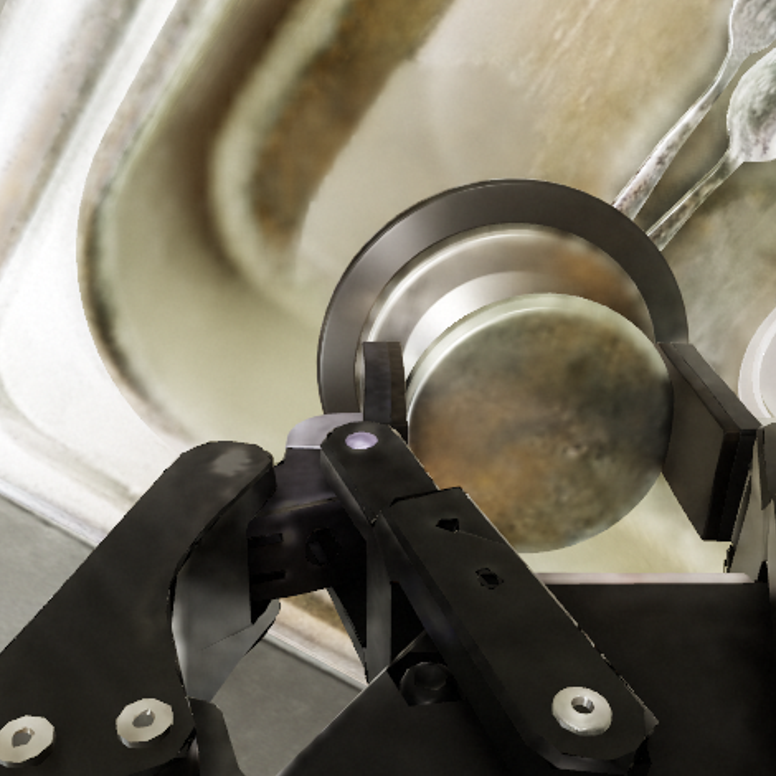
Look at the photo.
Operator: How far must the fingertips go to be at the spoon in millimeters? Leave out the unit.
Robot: 202
